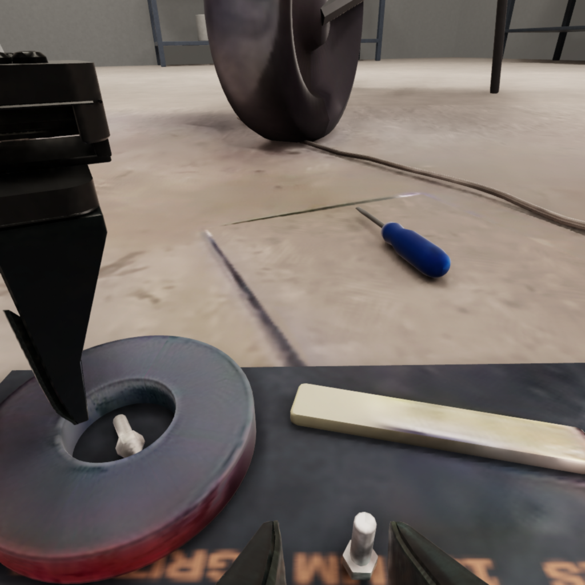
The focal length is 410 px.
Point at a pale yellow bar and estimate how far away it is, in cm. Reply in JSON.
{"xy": [488, 441], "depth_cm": 14.7}
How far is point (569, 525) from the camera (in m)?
0.13
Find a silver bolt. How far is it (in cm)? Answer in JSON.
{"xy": [362, 565], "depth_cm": 11.3}
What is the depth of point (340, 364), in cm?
20.2
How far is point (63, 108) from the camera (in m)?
0.08
